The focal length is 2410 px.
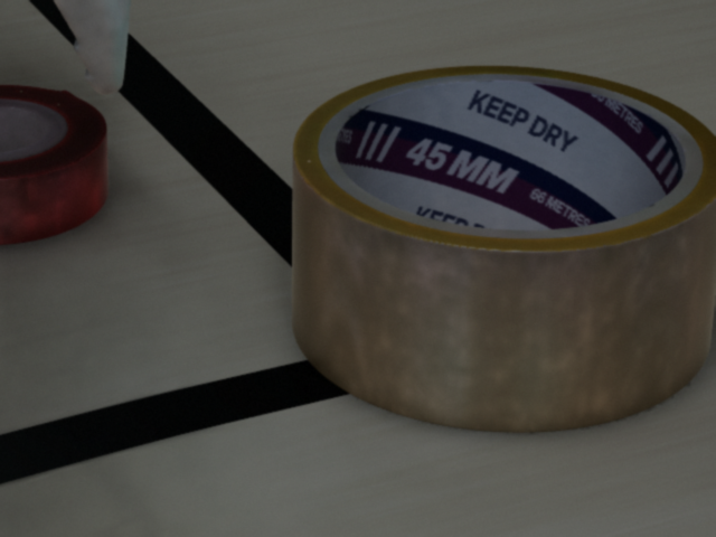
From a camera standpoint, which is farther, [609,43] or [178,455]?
[609,43]

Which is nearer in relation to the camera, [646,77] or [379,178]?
[379,178]

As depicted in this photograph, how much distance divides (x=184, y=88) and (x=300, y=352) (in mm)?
147

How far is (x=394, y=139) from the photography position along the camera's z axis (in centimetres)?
55.7

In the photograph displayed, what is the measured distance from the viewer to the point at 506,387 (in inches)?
19.67

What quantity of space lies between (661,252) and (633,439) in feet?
0.131

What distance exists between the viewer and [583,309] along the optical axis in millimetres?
493

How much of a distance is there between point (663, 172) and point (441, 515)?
4.32 inches

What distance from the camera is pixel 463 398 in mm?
502

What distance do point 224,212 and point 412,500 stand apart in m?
0.134

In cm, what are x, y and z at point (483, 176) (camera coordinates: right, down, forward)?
(3.0, -2.2, 57.2)

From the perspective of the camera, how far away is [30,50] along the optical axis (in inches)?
26.81

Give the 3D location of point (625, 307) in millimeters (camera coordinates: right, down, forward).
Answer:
(55, 8, 497)

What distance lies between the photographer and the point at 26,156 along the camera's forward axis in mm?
578

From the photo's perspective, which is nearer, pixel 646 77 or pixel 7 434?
pixel 7 434

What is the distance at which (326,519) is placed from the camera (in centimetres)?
47.5

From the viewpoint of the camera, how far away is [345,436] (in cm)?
50.3

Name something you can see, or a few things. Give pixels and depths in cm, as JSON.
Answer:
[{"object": "large yellow tape roll", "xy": [432, 248], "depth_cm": 48.9}]
